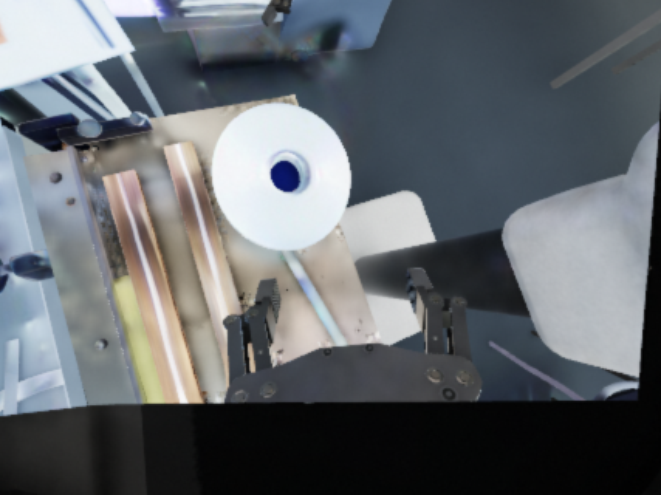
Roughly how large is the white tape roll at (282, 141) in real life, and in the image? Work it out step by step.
True size ≈ 15.6 cm
Edge pixels: (280, 103), (280, 250)
Size in pixels = 250 − 103 = 147 px
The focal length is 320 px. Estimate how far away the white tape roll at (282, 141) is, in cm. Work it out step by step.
Distance from the camera = focal length × true size / size in pixels = 320 × 15.6 / 147 = 34.0 cm
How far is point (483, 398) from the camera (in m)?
1.35
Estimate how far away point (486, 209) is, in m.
1.52
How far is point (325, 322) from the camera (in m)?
0.38
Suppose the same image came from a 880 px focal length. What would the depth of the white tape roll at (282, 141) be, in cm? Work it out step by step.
Distance from the camera = focal length × true size / size in pixels = 880 × 15.6 / 147 = 93.4 cm
